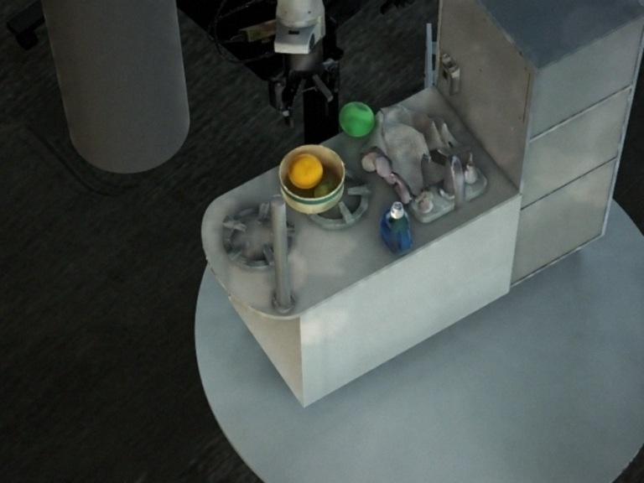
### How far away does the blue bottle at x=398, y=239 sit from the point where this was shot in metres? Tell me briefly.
The camera is separated from the blue bottle at x=398, y=239 by 3.65 m.

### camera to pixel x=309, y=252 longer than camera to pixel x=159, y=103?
Yes.

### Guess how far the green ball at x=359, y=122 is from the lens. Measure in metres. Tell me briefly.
The depth of the green ball at x=359, y=122 is 3.79 m.

